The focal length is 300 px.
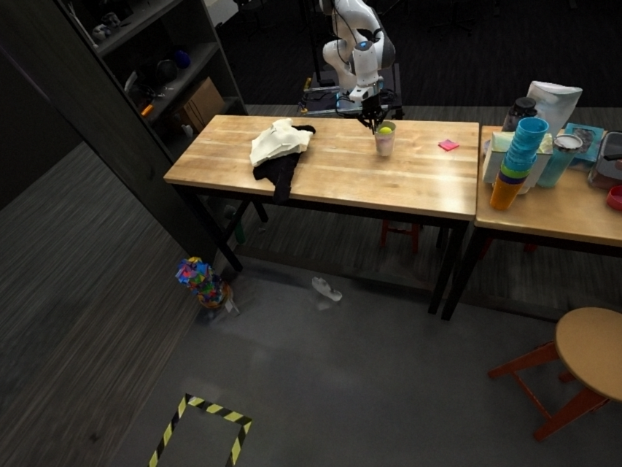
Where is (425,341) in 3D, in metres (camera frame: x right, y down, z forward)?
(0.706, 0.663, 1.854)

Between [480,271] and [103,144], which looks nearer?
[103,144]

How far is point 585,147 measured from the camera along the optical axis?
3.858 feet

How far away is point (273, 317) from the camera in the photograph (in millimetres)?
2153

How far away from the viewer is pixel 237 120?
189.3 cm

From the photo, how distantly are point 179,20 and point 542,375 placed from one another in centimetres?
329.0

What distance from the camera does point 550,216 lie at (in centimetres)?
108.4

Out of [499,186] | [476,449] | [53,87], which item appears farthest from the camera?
[476,449]

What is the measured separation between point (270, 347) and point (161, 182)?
4.231 ft

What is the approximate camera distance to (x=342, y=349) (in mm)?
1924

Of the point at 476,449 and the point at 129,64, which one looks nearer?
the point at 476,449

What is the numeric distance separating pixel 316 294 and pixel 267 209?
3.340 ft

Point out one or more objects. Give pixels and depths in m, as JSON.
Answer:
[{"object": "white cloth", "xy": [276, 141], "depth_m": 1.472}]

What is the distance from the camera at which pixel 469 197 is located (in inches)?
47.28

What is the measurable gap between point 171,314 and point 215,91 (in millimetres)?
1782

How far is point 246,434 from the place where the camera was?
1741 mm

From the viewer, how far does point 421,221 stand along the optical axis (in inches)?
50.57

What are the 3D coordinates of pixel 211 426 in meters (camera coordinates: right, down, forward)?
(-0.593, 1.150, 1.805)
